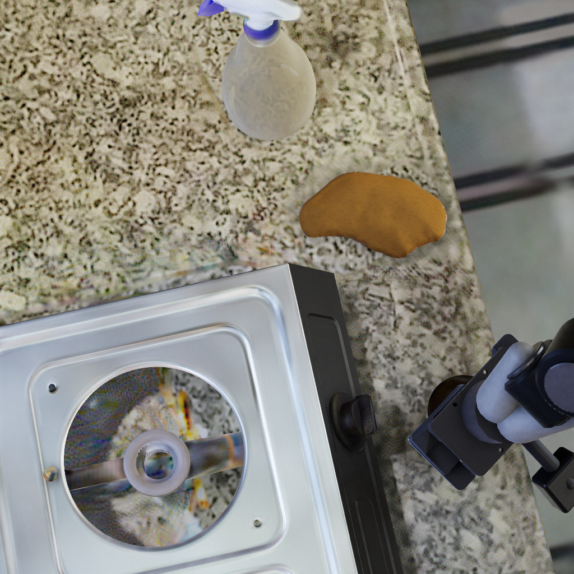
Is it more than 100 cm from the camera to the translucent spray bottle at 262,100? Return a boolean.
True
Guess how far pixel 102,376 is from the lens.
About 132 cm
Tell me the distance from the camera to pixel 159,439.
About 132 cm
From the camera, how far is pixel 116,474?
About 132 cm
Say the depth of pixel 232,369.
About 131 cm
